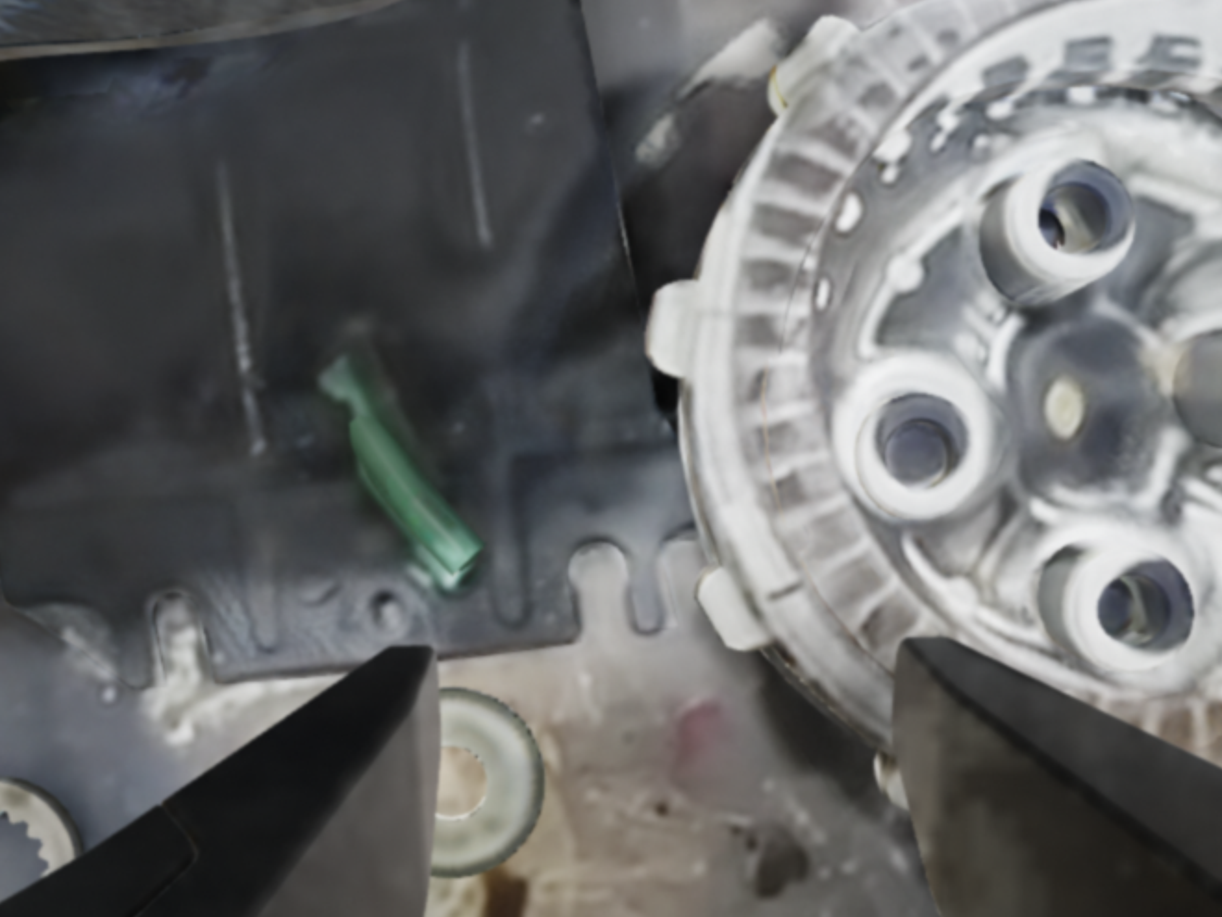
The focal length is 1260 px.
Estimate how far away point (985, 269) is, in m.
0.18
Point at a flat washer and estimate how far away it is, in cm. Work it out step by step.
Location: (495, 840)
Opposite edges: (485, 870), (494, 698)
Size in pixels = sqrt((494 - 485)**2 + (870 - 698)**2) = 172 px
True size ~ 2.6 cm
Depth = focal length * true size / size in pixels = 1260 * 2.6 / 172 = 19.0 cm
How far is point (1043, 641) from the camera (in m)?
0.17
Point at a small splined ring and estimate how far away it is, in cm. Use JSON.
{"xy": [67, 838], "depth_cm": 19.4}
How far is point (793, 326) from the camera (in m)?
0.17
